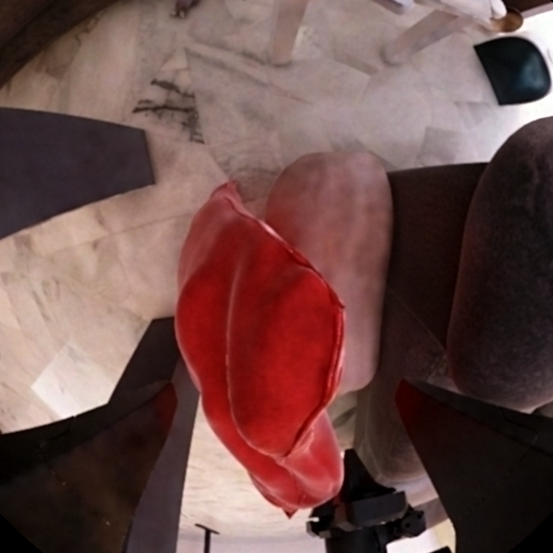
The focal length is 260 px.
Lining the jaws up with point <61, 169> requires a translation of 28 centimetres to the left and 11 centimetres up.
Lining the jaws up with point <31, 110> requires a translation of 29 centimetres to the left and 19 centimetres up.
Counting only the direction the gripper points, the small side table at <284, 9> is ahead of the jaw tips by 26 centimetres.
